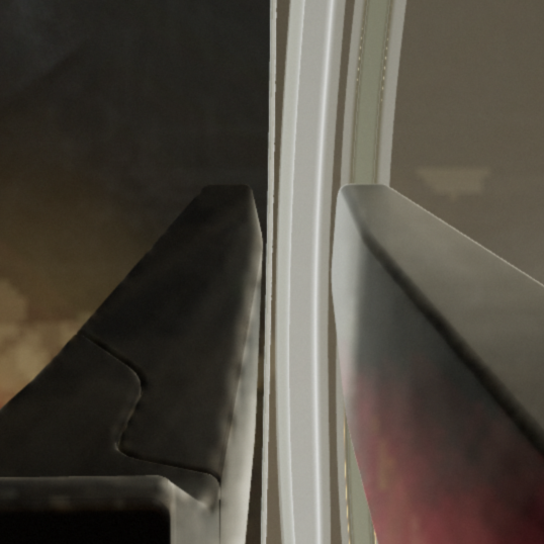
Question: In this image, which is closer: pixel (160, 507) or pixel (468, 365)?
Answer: pixel (160, 507)

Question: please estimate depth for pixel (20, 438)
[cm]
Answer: about 6.4 cm

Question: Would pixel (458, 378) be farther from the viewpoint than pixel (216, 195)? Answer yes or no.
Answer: no

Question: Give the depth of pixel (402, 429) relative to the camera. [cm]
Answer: about 8.9 cm

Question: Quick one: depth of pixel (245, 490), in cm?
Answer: about 9.1 cm

